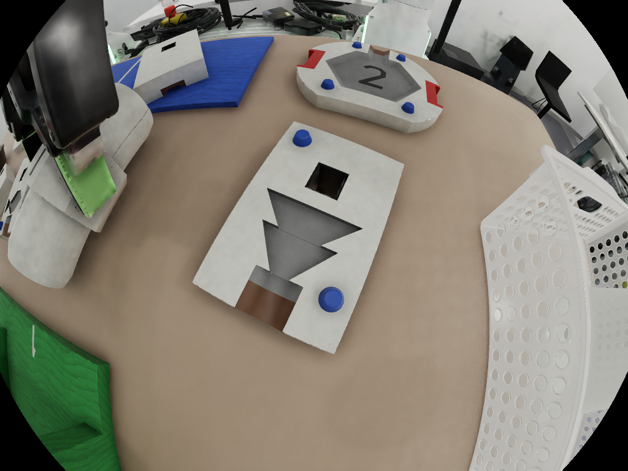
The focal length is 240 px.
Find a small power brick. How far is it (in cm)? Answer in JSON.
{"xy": [302, 23], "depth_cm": 45.4}
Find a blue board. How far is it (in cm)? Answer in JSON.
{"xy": [228, 83], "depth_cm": 15.8}
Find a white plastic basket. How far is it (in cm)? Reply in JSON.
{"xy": [523, 303], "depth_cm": 8.2}
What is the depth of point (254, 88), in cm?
16.5
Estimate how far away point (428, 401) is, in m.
0.096
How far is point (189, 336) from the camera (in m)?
0.102
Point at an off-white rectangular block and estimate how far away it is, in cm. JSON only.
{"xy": [299, 270], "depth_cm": 9.8}
